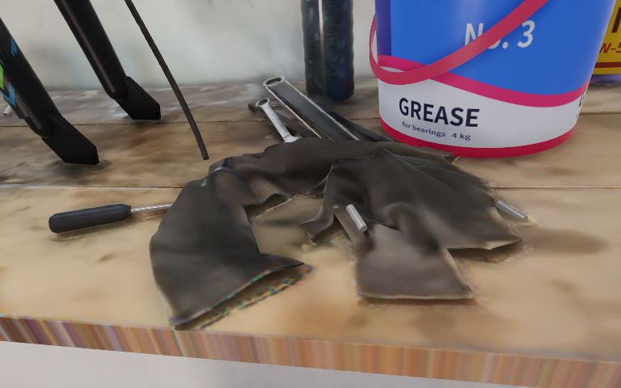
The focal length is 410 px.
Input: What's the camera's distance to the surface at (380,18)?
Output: ~350 millimeters.
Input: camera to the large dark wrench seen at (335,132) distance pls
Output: ~386 millimeters.
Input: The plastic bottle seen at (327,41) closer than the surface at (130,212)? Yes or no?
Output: No.
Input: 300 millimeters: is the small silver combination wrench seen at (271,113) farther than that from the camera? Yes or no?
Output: Yes.
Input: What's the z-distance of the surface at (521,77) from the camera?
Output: ~299 millimeters.
